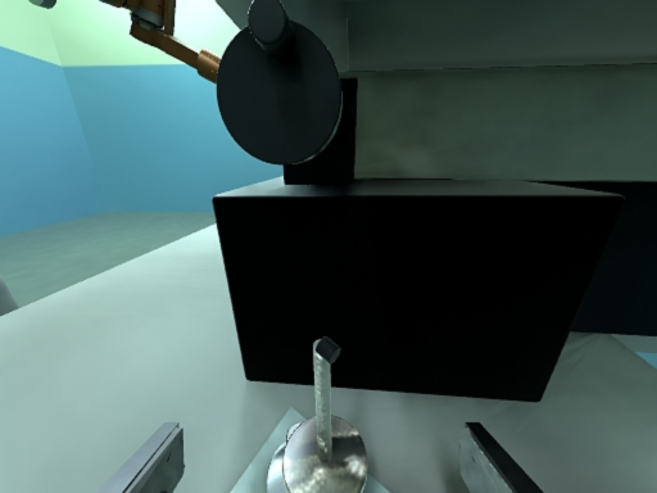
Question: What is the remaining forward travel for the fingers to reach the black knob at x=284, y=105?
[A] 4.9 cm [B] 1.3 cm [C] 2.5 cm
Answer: C

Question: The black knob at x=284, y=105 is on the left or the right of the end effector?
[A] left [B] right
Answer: A

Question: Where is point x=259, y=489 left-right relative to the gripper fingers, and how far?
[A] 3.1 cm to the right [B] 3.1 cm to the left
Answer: B

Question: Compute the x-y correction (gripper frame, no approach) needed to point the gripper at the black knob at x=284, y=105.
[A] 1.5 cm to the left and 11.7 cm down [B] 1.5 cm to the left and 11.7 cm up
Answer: B

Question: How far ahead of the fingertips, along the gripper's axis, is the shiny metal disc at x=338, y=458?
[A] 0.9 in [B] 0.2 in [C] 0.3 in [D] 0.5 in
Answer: A

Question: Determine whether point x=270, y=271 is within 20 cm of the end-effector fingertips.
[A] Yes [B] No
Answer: A

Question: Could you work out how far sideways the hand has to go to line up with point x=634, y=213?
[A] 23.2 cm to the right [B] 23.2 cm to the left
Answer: A

